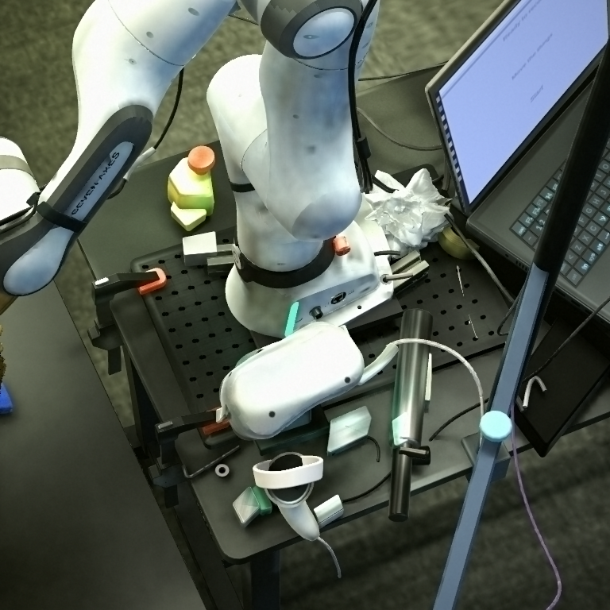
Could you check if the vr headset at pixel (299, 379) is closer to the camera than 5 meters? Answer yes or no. Yes
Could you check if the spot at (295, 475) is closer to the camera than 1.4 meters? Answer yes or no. No
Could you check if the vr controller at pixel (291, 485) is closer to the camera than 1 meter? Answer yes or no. No
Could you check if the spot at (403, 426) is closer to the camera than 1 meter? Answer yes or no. No
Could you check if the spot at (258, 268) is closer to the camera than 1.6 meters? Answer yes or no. No
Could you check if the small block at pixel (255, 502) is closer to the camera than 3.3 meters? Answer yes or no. Yes
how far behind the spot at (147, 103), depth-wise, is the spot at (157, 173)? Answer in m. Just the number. 0.75
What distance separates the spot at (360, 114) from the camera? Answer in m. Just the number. 2.62
